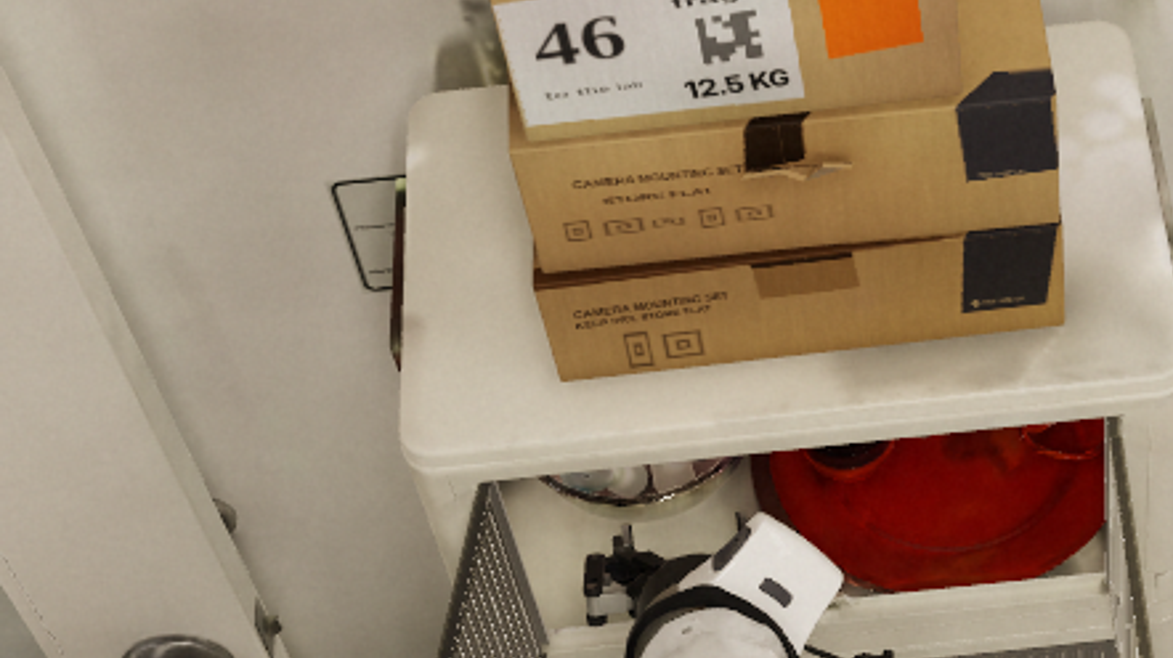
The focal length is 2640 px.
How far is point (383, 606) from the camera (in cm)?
236.5
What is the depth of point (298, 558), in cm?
229.2
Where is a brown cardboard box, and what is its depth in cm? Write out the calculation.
Position in the image: (757, 287)
Edges: (541, 313), (1063, 289)
Size in the image = √((1063 − 541)² + (313 − 289)²) = 523 px
True size ≈ 30.6 cm
Depth = focal length × true size / size in the image = 2640 × 30.6 / 523 = 154.5 cm
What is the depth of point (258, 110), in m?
1.841
